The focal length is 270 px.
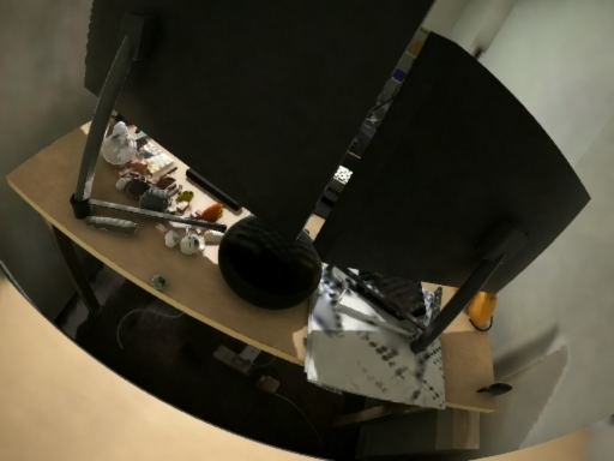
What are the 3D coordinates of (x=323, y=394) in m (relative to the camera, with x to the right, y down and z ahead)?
(0.071, 0.719, 1.060)

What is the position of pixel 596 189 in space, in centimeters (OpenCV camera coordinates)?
(83.3, -11.9, 46.7)

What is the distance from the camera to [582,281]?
0.447m

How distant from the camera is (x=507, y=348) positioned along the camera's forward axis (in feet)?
1.989

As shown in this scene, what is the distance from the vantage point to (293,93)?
0.266 metres

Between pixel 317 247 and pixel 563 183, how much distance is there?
0.415 m

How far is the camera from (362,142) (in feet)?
3.829

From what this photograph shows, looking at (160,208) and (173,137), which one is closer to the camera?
(173,137)

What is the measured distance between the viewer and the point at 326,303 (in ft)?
1.528

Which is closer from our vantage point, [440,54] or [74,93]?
[440,54]

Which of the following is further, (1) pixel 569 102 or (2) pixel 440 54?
(1) pixel 569 102

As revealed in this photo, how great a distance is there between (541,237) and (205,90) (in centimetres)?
58.8

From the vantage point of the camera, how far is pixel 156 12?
257 millimetres

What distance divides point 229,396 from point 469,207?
1.045 meters

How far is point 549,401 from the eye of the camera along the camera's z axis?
1.249 feet

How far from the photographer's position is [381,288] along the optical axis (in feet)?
1.662

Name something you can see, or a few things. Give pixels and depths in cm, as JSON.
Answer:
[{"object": "monitor", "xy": [264, 107], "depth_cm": 28.4}]

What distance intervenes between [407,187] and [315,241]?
0.497 ft
